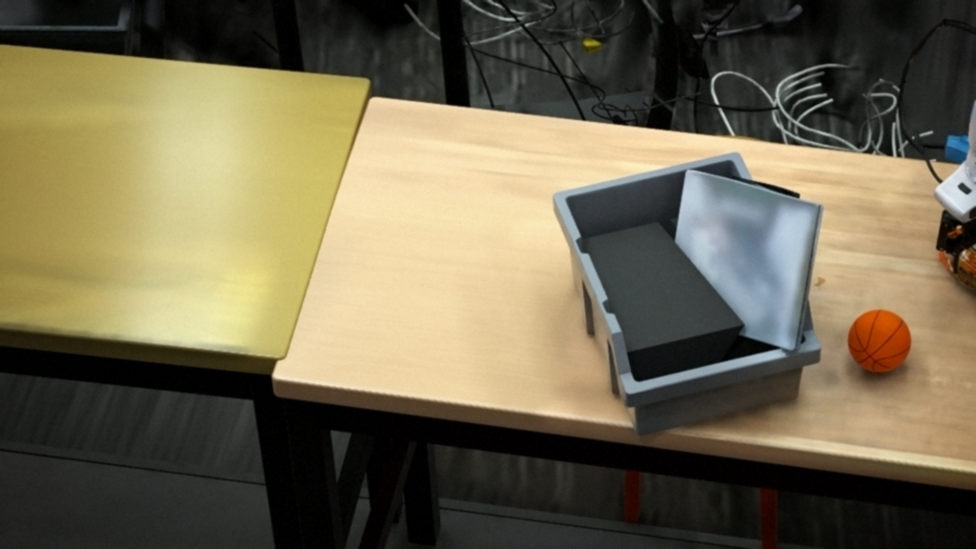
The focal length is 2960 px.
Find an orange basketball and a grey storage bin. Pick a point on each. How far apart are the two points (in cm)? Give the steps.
Orange basketball: at (876, 340), depth ≈ 405.3 cm
Grey storage bin: at (662, 399), depth ≈ 397.1 cm
Gap across the image ≈ 30.7 cm
Depth gap = 405.3 − 397.1 = 8.2 cm
Distance = √(gap across the image² + depth gap²) = √(30.7² + 8.2²) = 31.8 cm
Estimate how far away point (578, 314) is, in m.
4.214
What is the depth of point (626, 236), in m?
4.159
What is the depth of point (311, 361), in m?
4.171
